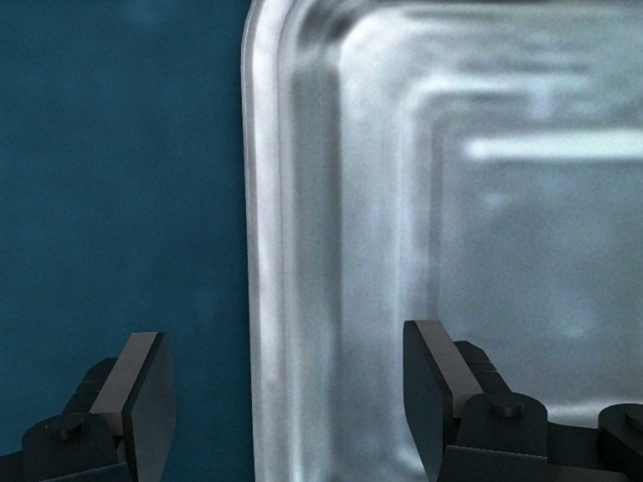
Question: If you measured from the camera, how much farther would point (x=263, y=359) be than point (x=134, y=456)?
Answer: 69 mm.

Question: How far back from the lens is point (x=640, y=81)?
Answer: 194 mm.

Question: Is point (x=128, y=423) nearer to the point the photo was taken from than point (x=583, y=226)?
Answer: Yes.

